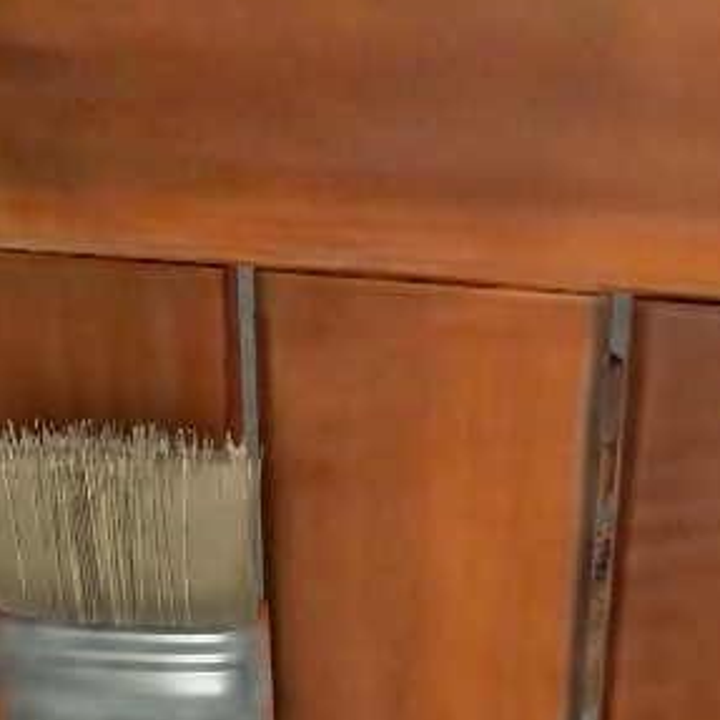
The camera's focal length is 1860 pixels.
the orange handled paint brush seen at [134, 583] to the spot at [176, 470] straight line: 17 millimeters.
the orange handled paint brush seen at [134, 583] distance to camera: 230 millimeters.
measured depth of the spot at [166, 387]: 228 millimeters.
